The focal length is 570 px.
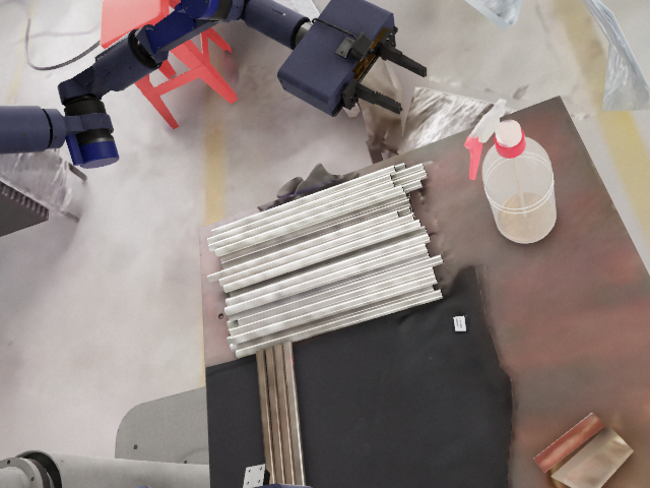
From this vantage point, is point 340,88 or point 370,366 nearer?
point 340,88

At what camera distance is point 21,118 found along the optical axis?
851 mm

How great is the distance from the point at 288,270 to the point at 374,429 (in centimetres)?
28.8

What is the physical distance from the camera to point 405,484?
0.774 meters

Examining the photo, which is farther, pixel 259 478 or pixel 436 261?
pixel 436 261

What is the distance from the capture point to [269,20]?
76.7 centimetres

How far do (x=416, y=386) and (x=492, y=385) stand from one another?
4.15 inches

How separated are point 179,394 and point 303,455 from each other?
676 millimetres

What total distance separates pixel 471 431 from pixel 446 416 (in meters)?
0.039

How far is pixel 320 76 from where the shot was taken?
0.724m

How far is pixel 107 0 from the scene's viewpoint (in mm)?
2057

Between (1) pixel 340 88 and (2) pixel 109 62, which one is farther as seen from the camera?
(2) pixel 109 62

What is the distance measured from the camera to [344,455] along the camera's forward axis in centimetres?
82.1

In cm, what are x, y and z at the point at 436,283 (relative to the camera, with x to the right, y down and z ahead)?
(16.7, 5.9, 85.4)

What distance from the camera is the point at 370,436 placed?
32.20 inches

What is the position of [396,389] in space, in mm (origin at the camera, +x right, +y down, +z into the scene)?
(104, 212, 830)

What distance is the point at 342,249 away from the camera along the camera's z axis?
36.20 inches
